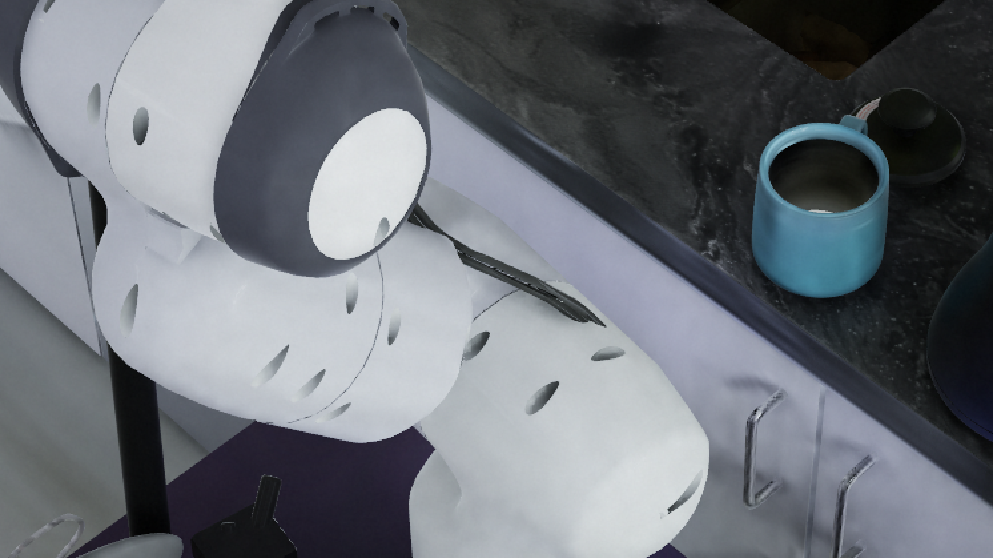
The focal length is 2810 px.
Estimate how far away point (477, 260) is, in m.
1.422
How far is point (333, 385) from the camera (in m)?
1.267
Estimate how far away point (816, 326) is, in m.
1.800
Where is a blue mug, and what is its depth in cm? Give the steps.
Pixel: (827, 176)
Edge pixels: (815, 298), (826, 122)
Span in the image = sqrt((826 - 815)^2 + (298 - 122)^2) = 176 px
Physical span: about 11.3 cm
Depth = focal length * physical span / span in the image = 2810 * 11.3 / 176 = 180.4 cm
